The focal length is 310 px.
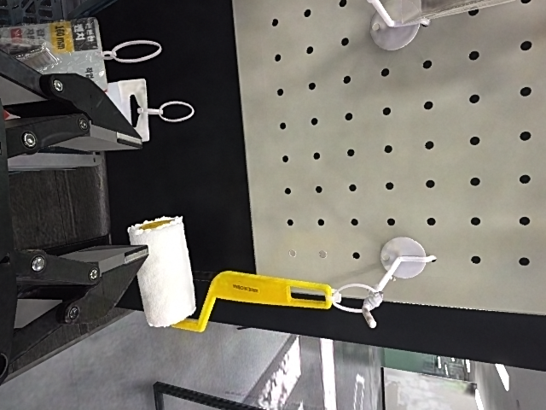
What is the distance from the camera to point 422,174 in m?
0.240

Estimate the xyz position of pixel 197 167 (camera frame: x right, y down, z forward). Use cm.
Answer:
(-9.3, -4.6, 38.9)

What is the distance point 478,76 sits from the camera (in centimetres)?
21.8

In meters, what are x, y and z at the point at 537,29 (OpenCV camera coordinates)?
(0.170, -0.113, 0.202)

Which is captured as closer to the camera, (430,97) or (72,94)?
(72,94)

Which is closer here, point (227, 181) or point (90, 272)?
point (90, 272)

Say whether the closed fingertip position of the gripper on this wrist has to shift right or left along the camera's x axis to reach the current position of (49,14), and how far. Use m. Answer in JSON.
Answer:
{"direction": "left", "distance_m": 0.201}

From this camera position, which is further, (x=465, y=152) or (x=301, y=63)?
(x=301, y=63)

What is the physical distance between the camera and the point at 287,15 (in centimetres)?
26.5

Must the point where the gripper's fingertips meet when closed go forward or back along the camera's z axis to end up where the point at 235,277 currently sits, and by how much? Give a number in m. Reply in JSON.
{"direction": "forward", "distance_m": 0.072}

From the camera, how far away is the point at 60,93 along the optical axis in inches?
4.09

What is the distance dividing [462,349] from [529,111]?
7.95 inches

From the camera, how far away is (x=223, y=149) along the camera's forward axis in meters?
0.372

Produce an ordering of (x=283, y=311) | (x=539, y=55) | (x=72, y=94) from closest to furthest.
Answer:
(x=72, y=94), (x=539, y=55), (x=283, y=311)

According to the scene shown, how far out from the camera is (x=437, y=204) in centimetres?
23.8

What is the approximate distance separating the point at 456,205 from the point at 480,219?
0.018m

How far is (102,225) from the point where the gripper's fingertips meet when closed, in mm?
338

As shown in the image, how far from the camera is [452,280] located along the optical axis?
24.1cm

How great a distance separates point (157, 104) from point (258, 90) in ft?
0.607

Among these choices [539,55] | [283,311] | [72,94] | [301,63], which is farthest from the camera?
[283,311]

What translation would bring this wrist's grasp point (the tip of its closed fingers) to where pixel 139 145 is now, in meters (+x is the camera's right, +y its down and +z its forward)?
(0.013, -0.025, -0.006)

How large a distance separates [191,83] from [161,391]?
1519 mm

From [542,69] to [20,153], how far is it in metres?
0.281

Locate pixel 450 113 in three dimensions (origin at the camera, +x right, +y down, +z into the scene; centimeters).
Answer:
(12.8, -6.6, 22.7)

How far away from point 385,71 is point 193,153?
0.233 meters

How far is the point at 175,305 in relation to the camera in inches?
9.62

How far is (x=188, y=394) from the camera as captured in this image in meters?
1.382
